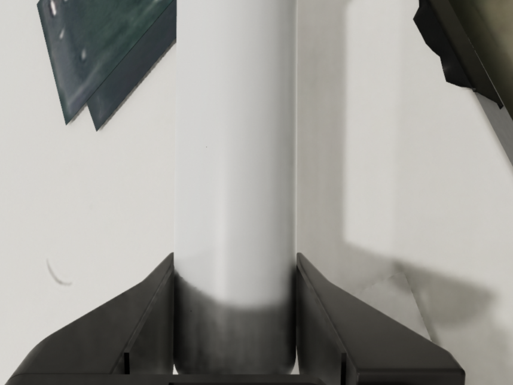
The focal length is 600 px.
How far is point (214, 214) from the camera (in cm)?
16.2
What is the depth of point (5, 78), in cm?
44.5
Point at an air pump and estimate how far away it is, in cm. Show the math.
Pixel: (246, 217)
Edges: (175, 127), (297, 127)
Size in pixels = 297 - 175 = 122 px
Physical size ≈ 3.5 cm
Depth = focal length × physical size / size in pixels = 600 × 3.5 / 122 = 17.2 cm
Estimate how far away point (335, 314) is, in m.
0.137
